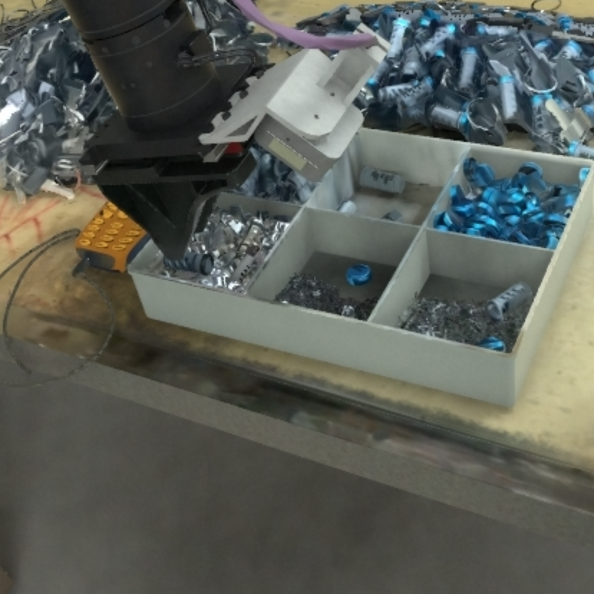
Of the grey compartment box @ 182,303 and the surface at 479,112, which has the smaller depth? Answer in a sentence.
The nearer to the camera, of the grey compartment box @ 182,303 and the surface at 479,112, is the grey compartment box @ 182,303.

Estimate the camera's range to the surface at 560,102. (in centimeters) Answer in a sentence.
The distance between the lens and the surface at 560,102 is 74 cm.

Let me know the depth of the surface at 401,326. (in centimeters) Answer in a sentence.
The estimated depth of the surface at 401,326 from the camera is 61 cm.

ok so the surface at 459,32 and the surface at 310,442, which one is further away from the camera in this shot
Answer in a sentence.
Out of the surface at 459,32 and the surface at 310,442, the one further from the camera is the surface at 459,32.

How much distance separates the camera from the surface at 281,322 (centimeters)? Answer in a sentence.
From the viewpoint of this photo, the surface at 281,322 is 61 cm away.

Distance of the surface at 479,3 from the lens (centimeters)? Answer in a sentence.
The distance from the camera to the surface at 479,3 is 89 cm.

